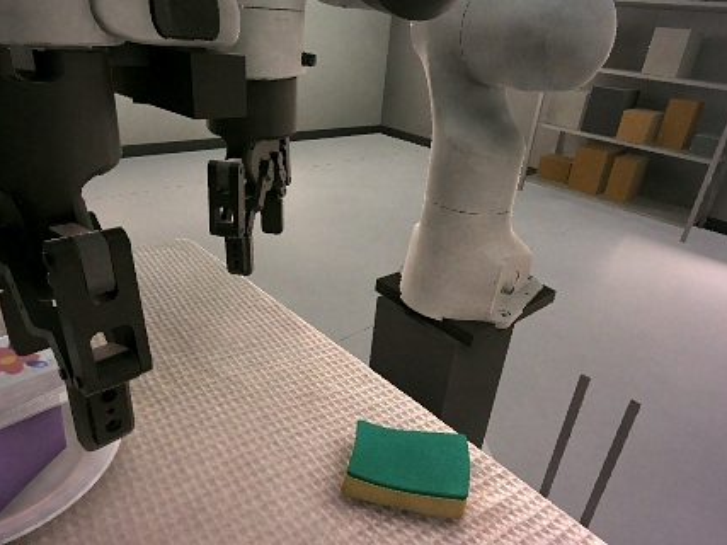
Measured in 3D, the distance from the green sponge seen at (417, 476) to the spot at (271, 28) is 35.1 centimetres.
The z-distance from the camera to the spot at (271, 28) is 36.0 centimetres.
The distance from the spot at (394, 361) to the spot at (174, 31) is 56.2 centimetres.
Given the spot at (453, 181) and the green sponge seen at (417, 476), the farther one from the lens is the spot at (453, 181).
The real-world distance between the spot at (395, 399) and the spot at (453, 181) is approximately 25.2 centimetres.
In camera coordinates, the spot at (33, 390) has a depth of 35.4 centimetres.
